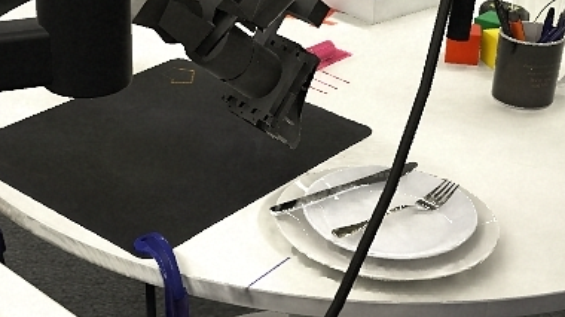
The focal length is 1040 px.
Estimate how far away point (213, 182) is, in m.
1.269
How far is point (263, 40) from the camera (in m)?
1.125
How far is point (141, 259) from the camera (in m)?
1.121
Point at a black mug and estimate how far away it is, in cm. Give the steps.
Pixel: (525, 87)
Edges: (530, 110), (542, 22)
Apparent span = sqrt((542 - 530)**2 + (110 - 22)**2) = 89 px
Actual span ~ 13.0 cm
Distance from the camera = focal length * actual span / apparent span = 1040 * 13.0 / 89 = 151.9 cm
